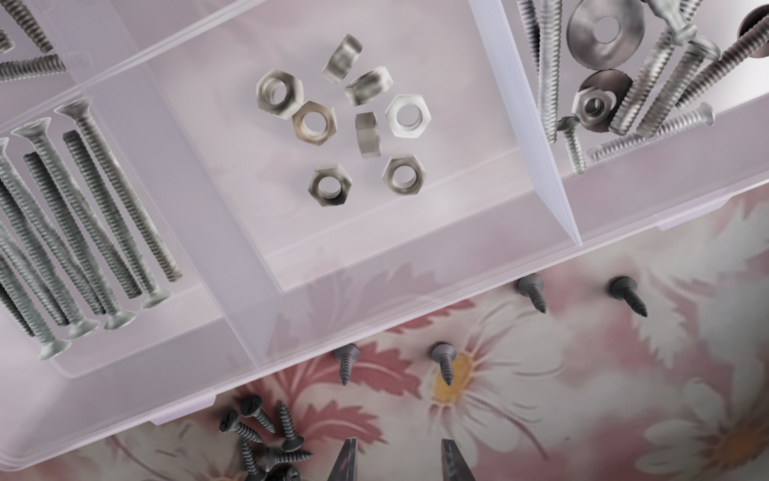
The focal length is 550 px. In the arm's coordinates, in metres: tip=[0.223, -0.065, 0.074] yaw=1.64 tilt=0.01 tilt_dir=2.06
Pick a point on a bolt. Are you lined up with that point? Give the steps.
Bolt: at (35, 246)
Spot straight below the gripper: (394, 324)
Error right in the image ≈ -0.099 m
Error up in the image ≈ 0.030 m
Image right, in the arm's axes = (cos(yaw), sin(yaw)) = (cos(1.64), sin(1.64)) = (-0.069, 0.998)
Image up, in the arm's axes = (-sin(yaw), cos(yaw)) = (-0.998, -0.069)
Move = error right × image right + error up × image up = -0.099 × (-0.069, 0.998) + 0.030 × (-0.998, -0.069) = (-0.023, -0.101) m
Goal = tip + move = (0.223, -0.065) + (-0.023, -0.101) = (0.200, -0.166) m
Length of the move = √((-0.023)² + (-0.101)²) = 0.104 m
Lined up (within 0.02 m)? 0.104 ≥ 0.02, so no
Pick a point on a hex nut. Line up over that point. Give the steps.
Hex nut: at (586, 95)
Spot straight below the gripper: (394, 324)
Error right in the image ≈ 0.046 m
Error up in the image ≈ 0.072 m
Image right, in the arm's axes = (cos(yaw), sin(yaw)) = (cos(1.64), sin(1.64)) = (-0.069, 0.998)
Image up, in the arm's axes = (-sin(yaw), cos(yaw)) = (-0.998, -0.069)
Move = error right × image right + error up × image up = 0.046 × (-0.069, 0.998) + 0.072 × (-0.998, -0.069) = (-0.075, 0.041) m
Goal = tip + move = (0.223, -0.065) + (-0.075, 0.041) = (0.148, -0.024) m
Length of the move = √((-0.075)² + 0.041²) = 0.085 m
Lined up to begin with (within 0.02 m)? 0.085 ≥ 0.02, so no
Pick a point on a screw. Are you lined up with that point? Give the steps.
Screw: at (548, 109)
Spot straight below the gripper: (394, 324)
Error right in the image ≈ 0.037 m
Error up in the image ≈ 0.069 m
Image right, in the arm's axes = (cos(yaw), sin(yaw)) = (cos(1.64), sin(1.64)) = (-0.069, 0.998)
Image up, in the arm's axes = (-sin(yaw), cos(yaw)) = (-0.998, -0.069)
Move = error right × image right + error up × image up = 0.037 × (-0.069, 0.998) + 0.069 × (-0.998, -0.069) = (-0.071, 0.032) m
Goal = tip + move = (0.223, -0.065) + (-0.071, 0.032) = (0.152, -0.033) m
Length of the move = √((-0.071)² + 0.032²) = 0.078 m
Lined up (within 0.02 m)? 0.078 ≥ 0.02, so no
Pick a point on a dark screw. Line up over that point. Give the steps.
Dark screw: at (253, 403)
Spot straight below the gripper: (394, 324)
Error right in the image ≈ -0.046 m
Error up in the image ≈ -0.028 m
Image right, in the arm's axes = (cos(yaw), sin(yaw)) = (cos(1.64), sin(1.64)) = (-0.069, 0.998)
Image up, in the arm's axes = (-sin(yaw), cos(yaw)) = (-0.998, -0.069)
Move = error right × image right + error up × image up = -0.046 × (-0.069, 0.998) + (-0.028) × (-0.998, -0.069) = (0.031, -0.044) m
Goal = tip + move = (0.223, -0.065) + (0.031, -0.044) = (0.254, -0.109) m
Length of the move = √(0.031² + (-0.044)²) = 0.054 m
Lined up to begin with (within 0.02 m)? 0.054 ≥ 0.02, so no
